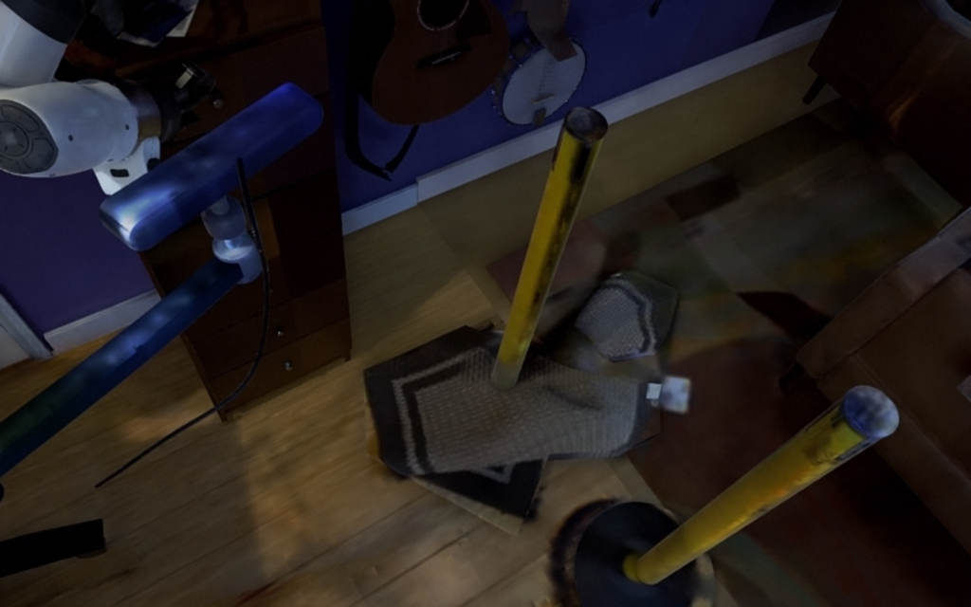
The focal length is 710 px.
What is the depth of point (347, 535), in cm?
171.8
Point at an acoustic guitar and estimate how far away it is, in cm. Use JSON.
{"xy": [458, 45], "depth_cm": 156.7}
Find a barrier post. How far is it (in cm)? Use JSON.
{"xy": [568, 171], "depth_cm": 116.9}
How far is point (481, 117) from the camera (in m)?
2.14
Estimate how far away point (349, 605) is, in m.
1.64
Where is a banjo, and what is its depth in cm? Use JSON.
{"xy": [545, 70], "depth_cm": 194.4}
